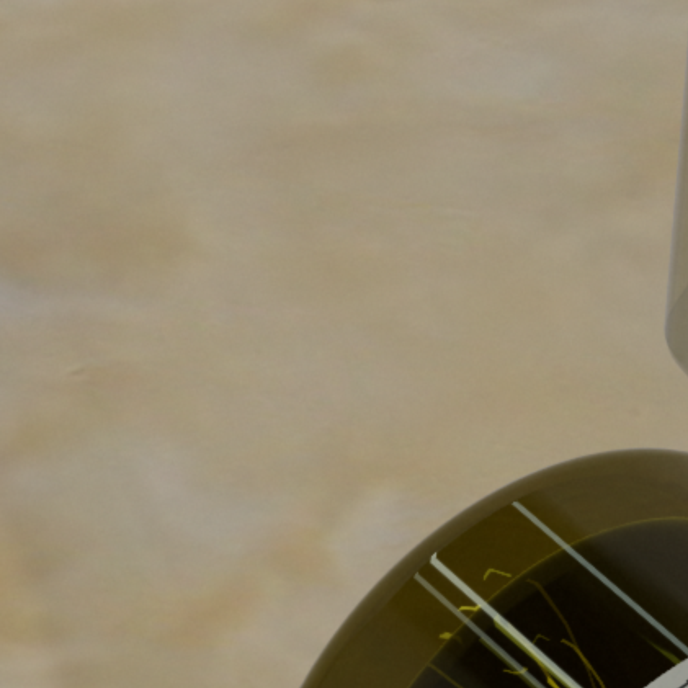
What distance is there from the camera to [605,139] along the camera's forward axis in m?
0.80

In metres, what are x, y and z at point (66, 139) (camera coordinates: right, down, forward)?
(-0.037, -0.027, 0.798)

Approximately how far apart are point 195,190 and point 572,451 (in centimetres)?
7.3

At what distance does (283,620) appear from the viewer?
0.72 metres

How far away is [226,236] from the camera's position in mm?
781

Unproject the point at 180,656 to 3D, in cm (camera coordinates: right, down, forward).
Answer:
(-1.9, 3.7, 71.0)

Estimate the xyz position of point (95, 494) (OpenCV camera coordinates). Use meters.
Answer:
(-0.030, 0.018, 0.735)

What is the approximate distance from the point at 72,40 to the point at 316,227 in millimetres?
55

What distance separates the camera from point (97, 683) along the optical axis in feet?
2.31

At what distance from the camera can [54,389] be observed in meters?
0.75

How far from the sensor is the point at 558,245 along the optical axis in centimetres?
78.2

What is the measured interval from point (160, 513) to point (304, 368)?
36 millimetres

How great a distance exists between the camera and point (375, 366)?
0.76 metres

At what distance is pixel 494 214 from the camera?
0.79 m

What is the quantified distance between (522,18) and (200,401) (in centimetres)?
10.0

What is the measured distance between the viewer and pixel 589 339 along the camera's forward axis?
0.77m

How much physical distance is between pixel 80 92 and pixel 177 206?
0.03 m
